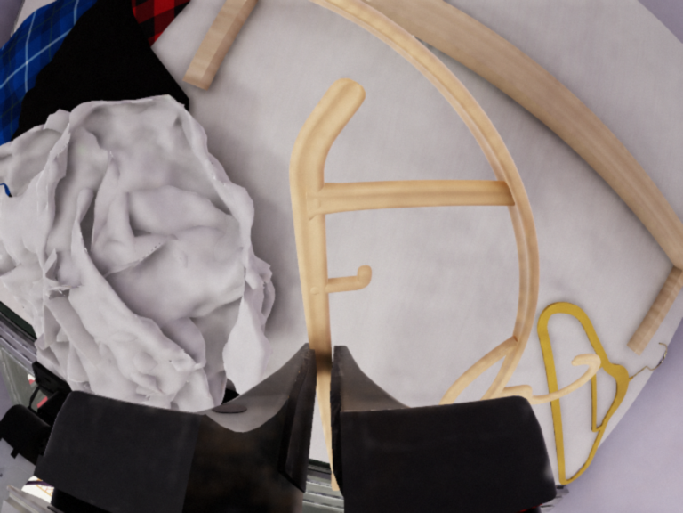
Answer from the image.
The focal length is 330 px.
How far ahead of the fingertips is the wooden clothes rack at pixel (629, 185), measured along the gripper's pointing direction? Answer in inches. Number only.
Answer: 5.4
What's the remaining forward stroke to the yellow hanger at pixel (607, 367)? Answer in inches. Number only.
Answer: 2.1
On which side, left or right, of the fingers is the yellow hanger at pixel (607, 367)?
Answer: right
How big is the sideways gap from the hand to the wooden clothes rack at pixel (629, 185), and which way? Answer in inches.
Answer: 11.6 right
